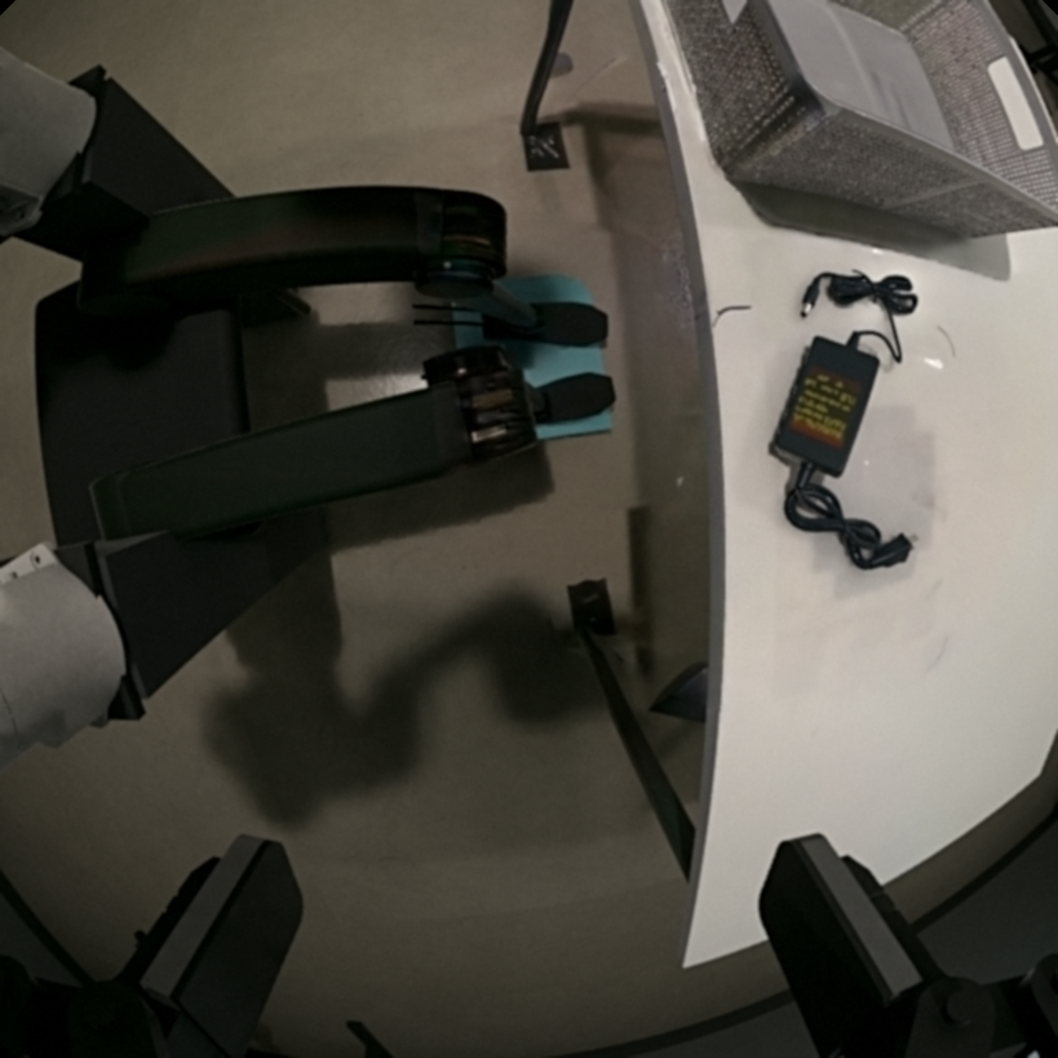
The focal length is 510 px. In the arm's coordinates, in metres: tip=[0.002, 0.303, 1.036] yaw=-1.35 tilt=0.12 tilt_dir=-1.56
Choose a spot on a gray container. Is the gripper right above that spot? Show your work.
Gray container: pixel (828, 127)
Spot straight below the gripper: (474, 467)
Offset right in the image ~ 0.186 m
Offset up in the image ~ 0.262 m
Image right, in the arm's axes = (cos(yaw), sin(yaw)) = (cos(-1.35), sin(-1.35)) = (0.219, -0.976)
Image up, in the arm's axes = (-sin(yaw), cos(yaw)) = (0.976, 0.219)
Move = offset right * image right + offset up * image up = 0.186 * (0.219, -0.976) + 0.262 * (0.976, 0.219) = (0.296, -0.124) m
New position = tip + move = (0.002, 0.303) + (0.296, -0.124) = (0.298, 0.179) m
Length of the move = sqrt(0.296**2 + (-0.124)**2) = 0.321 m
Lined up (within 0.02 m)? 0.321 >= 0.02, so no
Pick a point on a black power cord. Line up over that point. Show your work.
Black power cord: pixel (818, 444)
Spot straight below the gripper: (474, 467)
Offset right in the image ~ 0.213 m
Offset up in the image ~ 0.074 m
Image right, in the arm's axes = (cos(yaw), sin(yaw)) = (cos(-1.35), sin(-1.35)) = (0.219, -0.976)
Image up, in the arm's axes = (-sin(yaw), cos(yaw)) = (0.976, 0.219)
Move = offset right * image right + offset up * image up = 0.213 * (0.219, -0.976) + 0.074 * (0.976, 0.219) = (0.119, -0.192) m
New position = tip + move = (0.002, 0.303) + (0.119, -0.192) = (0.121, 0.111) m
Length of the move = sqrt(0.119**2 + (-0.192)**2) = 0.226 m
Lined up before the move (within 0.02 m)? 0.226 >= 0.02, so no
